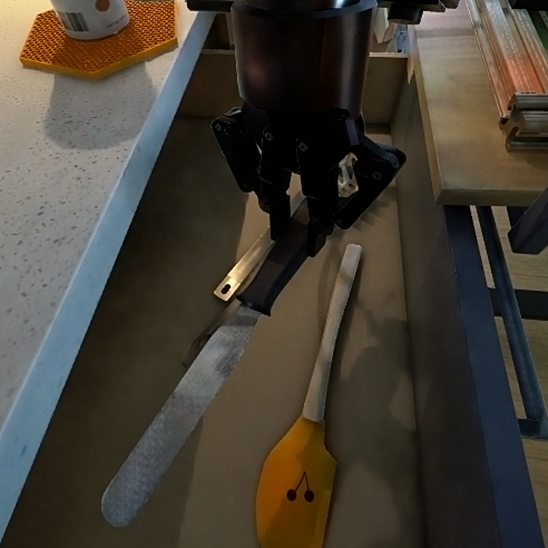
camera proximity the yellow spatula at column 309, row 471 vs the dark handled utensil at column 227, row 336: dark handled utensil
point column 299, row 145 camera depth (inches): 8.6
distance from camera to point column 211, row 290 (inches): 17.7
